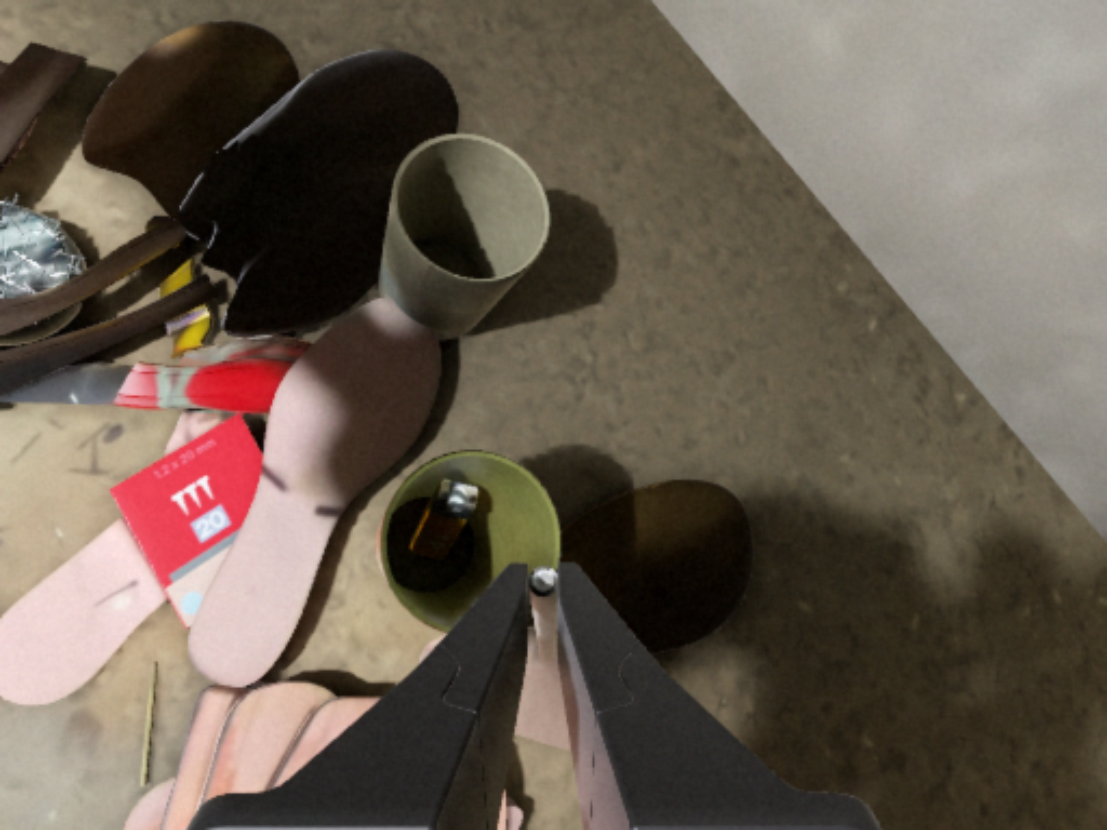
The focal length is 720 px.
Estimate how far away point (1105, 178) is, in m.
0.46
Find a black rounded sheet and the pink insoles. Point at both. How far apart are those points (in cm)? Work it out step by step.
Black rounded sheet: pixel (334, 126), depth ≈ 39.8 cm
Pink insoles: pixel (316, 472), depth ≈ 37.6 cm
Offset in the image plane ≈ 18.8 cm
Depth offset = 39.8 − 37.6 = 2.2 cm
Total distance = √(offset in the image plane² + depth offset²) = √(18.8² + 2.2²) = 18.9 cm
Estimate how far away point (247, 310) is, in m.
0.37
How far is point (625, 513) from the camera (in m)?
0.43
